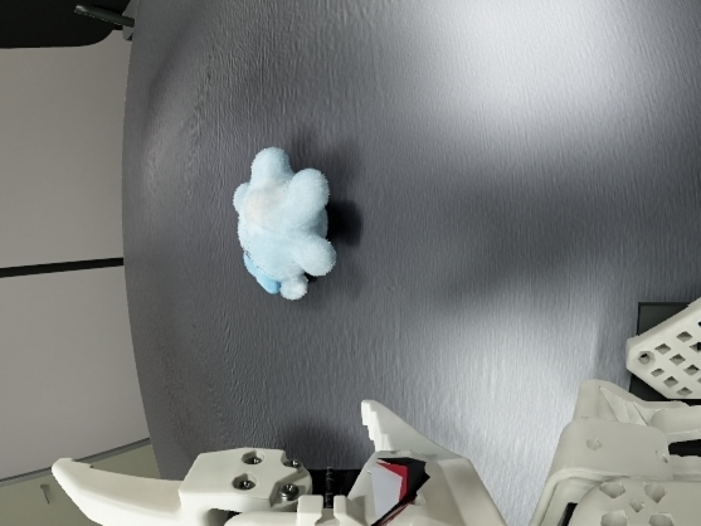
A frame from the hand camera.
Looking at this photo, what's the depth of the light blue doll at 287,235, in millimeters?
~207 millimeters

Less than 290 millimeters from the camera: is that where point 650,96 is? Return a boolean.
true

Find the real distance, not the image one, between point 650,96 and the light blue doll at 287,235. [millimeters]
~203 millimeters

Tell me the distance from the viewpoint to point 521,251. [millimeters]
~173 millimeters

